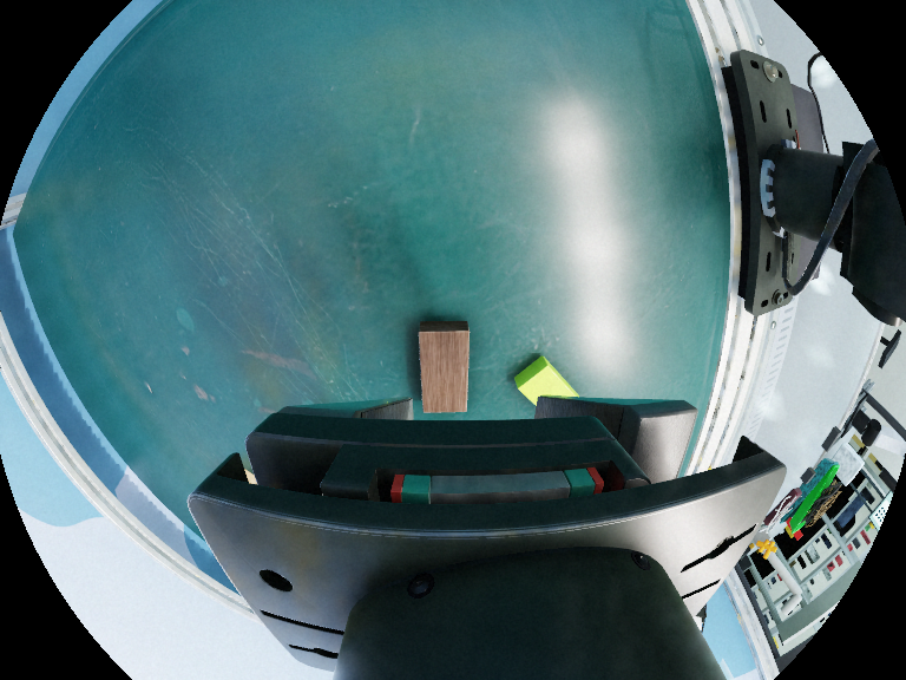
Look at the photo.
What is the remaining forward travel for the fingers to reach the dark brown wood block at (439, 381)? 5.6 centimetres
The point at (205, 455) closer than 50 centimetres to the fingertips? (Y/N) Y
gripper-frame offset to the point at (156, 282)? Left: 22.9 centimetres / up: 6.4 centimetres / forward: 4.4 centimetres
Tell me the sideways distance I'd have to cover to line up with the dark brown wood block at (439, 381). Left: 1.9 centimetres
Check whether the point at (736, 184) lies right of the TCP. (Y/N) Y
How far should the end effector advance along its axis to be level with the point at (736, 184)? 4.3 centimetres
